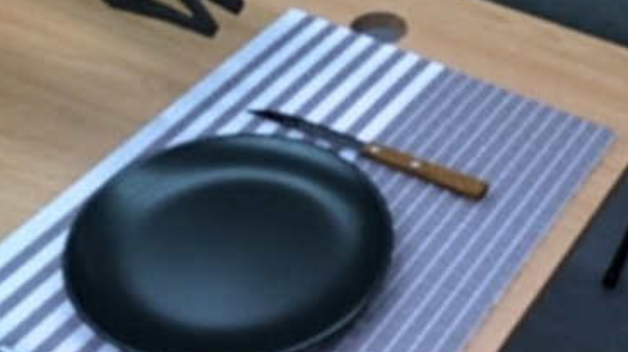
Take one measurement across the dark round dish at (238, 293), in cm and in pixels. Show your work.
True span ≈ 21.1 cm
Edge pixels: (61, 252), (393, 252)
Apparent span = 393 − 61 = 332 px
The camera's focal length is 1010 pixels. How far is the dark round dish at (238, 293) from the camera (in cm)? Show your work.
Distance from the camera = focal length × true span / apparent span = 1010 × 21.1 / 332 = 64.2 cm
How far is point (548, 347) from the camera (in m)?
1.449
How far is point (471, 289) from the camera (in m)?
0.657
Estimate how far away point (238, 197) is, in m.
0.698
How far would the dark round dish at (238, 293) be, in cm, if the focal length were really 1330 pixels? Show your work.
Distance from the camera = focal length × true span / apparent span = 1330 × 21.1 / 332 = 84.5 cm
